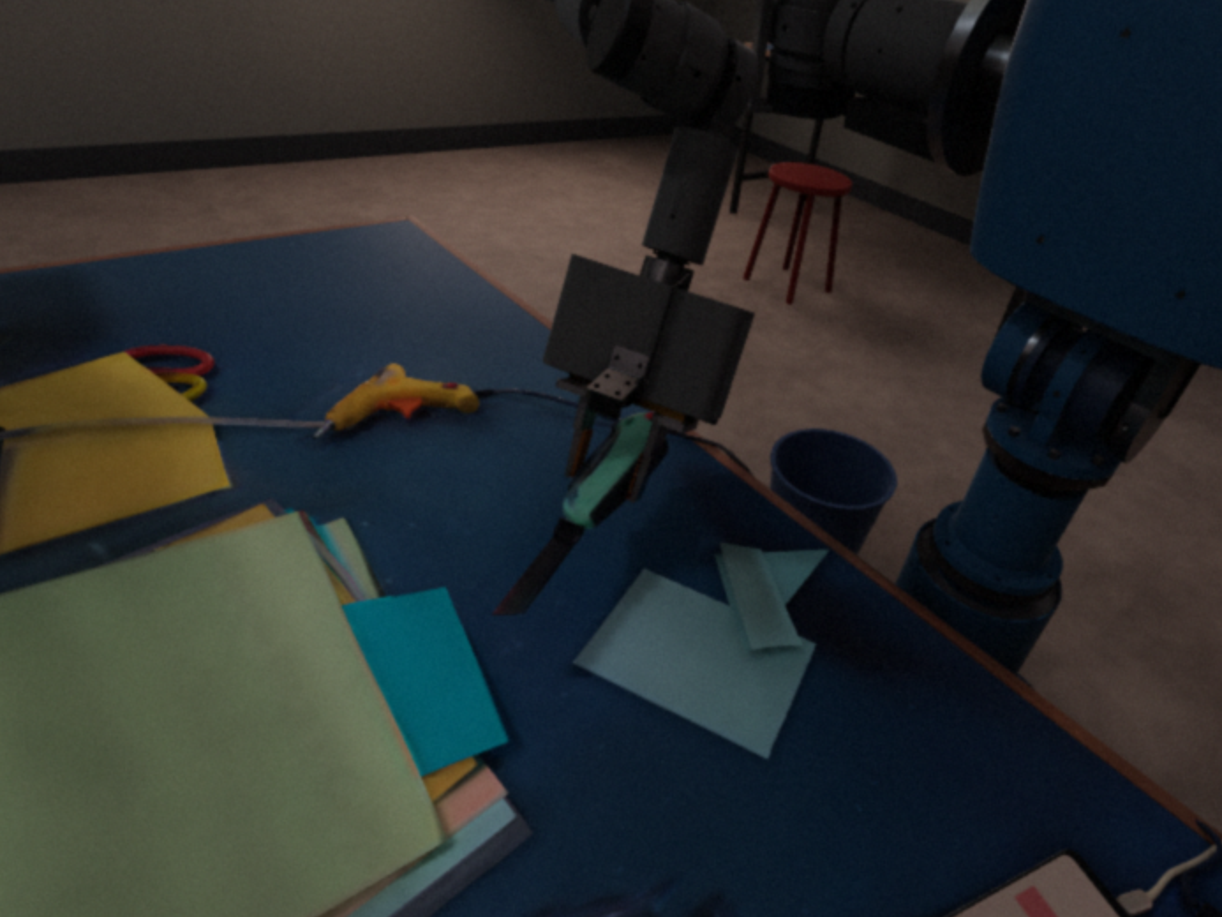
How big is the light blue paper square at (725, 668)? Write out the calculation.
True span ≈ 14.8 cm
Edges: (610, 613), (791, 701)
Span in the image = √((791 - 610)² + (701 - 613)²) = 201 px
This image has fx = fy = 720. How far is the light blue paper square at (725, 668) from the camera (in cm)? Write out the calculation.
Depth = focal length · true span / span in the image = 720 · 14.8 / 201 = 53.0 cm
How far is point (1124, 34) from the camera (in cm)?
47.8
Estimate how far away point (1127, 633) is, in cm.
165.8
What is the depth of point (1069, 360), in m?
0.617
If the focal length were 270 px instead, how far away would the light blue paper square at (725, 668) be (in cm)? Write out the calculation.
Depth = focal length · true span / span in the image = 270 · 14.8 / 201 = 19.9 cm
